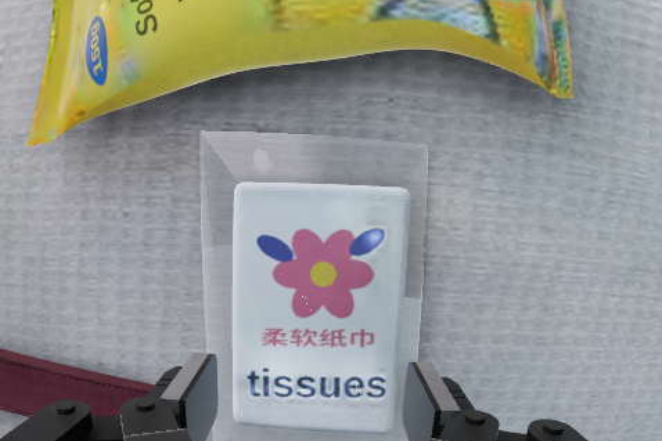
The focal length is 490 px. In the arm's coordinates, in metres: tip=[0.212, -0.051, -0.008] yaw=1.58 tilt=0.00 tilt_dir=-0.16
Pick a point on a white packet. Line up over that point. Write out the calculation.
White packet: at (345, 257)
Spot straight below the gripper: (313, 340)
Error right in the picture: about 0.011 m
Error up in the picture: about 0.034 m
Picture right, in the arm's axes = (cos(yaw), sin(yaw)) = (cos(1.58), sin(1.58)) = (-0.009, 1.000)
Picture up, in the arm's axes = (-sin(yaw), cos(yaw)) = (-1.000, -0.009)
Move = error right * picture right + error up * picture up = 0.011 * (-0.009, 1.000) + 0.034 * (-1.000, -0.009) = (-0.034, 0.011) m
New position = tip + move = (0.212, -0.051) + (-0.034, 0.011) = (0.178, -0.040) m
Length of the move = sqrt((-0.034)^2 + 0.011^2) = 0.036 m
Lined up before moving (within 0.02 m)? 0.036 >= 0.02, so no
